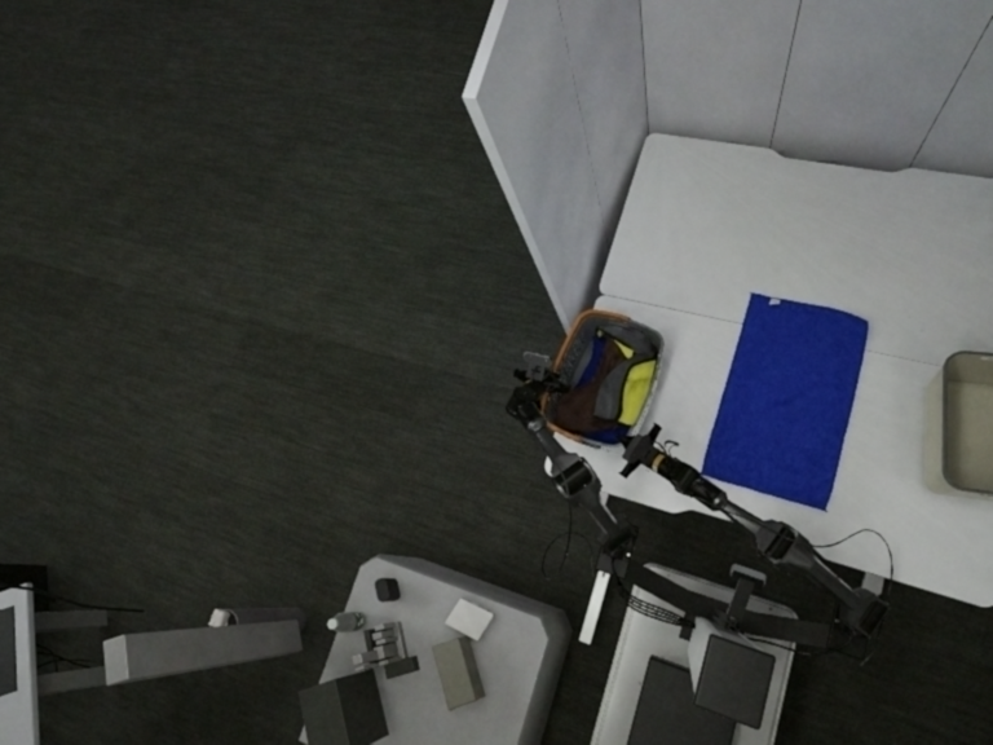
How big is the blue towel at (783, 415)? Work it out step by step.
Actual span: about 58.3 cm
Endpoints: (762, 493), (815, 304)
Apparent span = sqrt((815 - 762)^2 + (493 - 304)^2) = 196 px
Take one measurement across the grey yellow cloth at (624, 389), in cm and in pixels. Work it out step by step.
Actual span: about 28.6 cm
Endpoints: (624, 426), (626, 327)
Apparent span = sqrt((626 - 624)^2 + (426 - 327)^2) = 99 px
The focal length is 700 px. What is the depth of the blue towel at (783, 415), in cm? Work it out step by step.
Depth = focal length * actual span / apparent span = 700 * 58.3 / 196 = 208.2 cm
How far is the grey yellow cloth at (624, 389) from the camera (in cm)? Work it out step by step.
Depth = focal length * actual span / apparent span = 700 * 28.6 / 99 = 202.2 cm
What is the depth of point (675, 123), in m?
2.321
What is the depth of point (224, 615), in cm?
246.6
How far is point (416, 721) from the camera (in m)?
2.204
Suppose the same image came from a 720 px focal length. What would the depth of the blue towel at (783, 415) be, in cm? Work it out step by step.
Depth = focal length * actual span / apparent span = 720 * 58.3 / 196 = 214.2 cm
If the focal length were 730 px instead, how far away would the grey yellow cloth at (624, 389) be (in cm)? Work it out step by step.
Depth = focal length * actual span / apparent span = 730 * 28.6 / 99 = 210.9 cm
